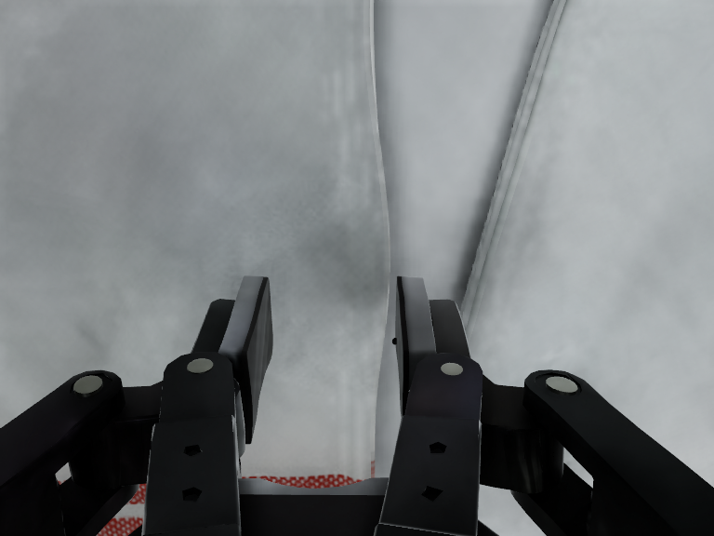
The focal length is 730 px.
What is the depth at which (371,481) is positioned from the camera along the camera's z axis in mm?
108

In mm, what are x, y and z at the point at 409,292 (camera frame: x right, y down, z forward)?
(12, 5, 162)

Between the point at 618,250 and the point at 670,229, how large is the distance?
1.3cm

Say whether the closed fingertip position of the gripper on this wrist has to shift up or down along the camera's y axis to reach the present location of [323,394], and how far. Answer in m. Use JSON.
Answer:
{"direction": "down", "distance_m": 0.027}

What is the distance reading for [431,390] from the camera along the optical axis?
0.414 ft

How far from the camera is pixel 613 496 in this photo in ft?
0.35

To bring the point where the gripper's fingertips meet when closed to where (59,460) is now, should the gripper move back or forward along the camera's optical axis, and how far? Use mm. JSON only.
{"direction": "back", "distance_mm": 63}

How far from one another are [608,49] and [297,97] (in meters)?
0.07

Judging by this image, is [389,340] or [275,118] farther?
[389,340]

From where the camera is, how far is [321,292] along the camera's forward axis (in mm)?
190

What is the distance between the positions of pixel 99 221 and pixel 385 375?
0.09 metres

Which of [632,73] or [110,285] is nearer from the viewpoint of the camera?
[632,73]

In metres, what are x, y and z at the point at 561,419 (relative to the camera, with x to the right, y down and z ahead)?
(0.033, 0.024, 0.117)

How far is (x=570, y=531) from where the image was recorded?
122 mm

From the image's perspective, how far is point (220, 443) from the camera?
10.6 centimetres

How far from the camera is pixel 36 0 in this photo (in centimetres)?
16.0

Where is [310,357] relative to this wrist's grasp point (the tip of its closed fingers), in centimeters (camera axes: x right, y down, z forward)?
(-0.7, 1.6, 2.1)

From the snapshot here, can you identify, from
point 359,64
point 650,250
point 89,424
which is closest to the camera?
point 89,424

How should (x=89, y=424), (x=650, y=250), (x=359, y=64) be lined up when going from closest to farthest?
(x=89, y=424)
(x=359, y=64)
(x=650, y=250)

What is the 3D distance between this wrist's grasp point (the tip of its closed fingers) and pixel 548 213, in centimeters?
5.8

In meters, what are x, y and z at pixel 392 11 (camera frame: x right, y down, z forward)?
(0.008, -0.058, 0.165)

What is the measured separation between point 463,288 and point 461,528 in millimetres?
108

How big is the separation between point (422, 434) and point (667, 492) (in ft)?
0.12

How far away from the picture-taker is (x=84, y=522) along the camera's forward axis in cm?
12.4

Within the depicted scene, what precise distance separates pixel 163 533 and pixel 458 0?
0.13 meters

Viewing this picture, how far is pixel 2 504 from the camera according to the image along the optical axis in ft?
0.34
